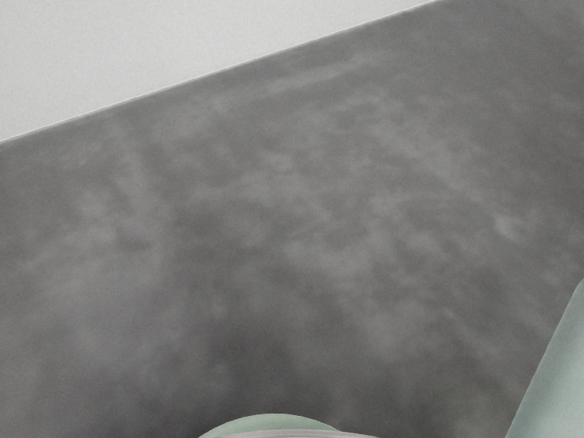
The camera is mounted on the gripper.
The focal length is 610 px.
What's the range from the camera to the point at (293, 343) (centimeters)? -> Approximately 28.0 centimeters
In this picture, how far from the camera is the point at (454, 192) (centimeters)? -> Approximately 33.6 centimeters
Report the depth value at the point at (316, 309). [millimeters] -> Approximately 291 millimeters
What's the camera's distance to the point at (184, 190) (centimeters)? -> Approximately 33.9 centimeters
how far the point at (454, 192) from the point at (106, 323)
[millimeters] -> Approximately 195 millimeters
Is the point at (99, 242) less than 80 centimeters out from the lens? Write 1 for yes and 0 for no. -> 1
